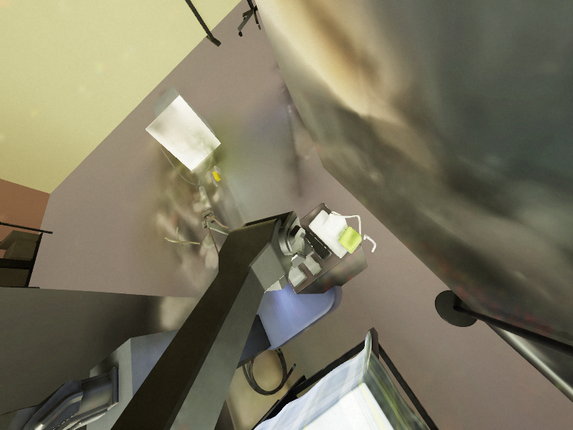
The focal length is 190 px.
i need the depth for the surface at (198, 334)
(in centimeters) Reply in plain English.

Estimated at 12.6 centimeters.

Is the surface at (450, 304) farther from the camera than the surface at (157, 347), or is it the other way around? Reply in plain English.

Looks like the surface at (450, 304).

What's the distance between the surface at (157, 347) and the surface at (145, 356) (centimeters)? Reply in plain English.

It's about 3.0 centimeters.

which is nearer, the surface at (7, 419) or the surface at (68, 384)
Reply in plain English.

The nearer one is the surface at (7, 419).

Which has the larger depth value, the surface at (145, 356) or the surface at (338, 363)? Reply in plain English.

The surface at (338, 363), I'd say.

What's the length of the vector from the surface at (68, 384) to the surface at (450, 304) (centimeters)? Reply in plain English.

I'd say 117.7 centimeters.

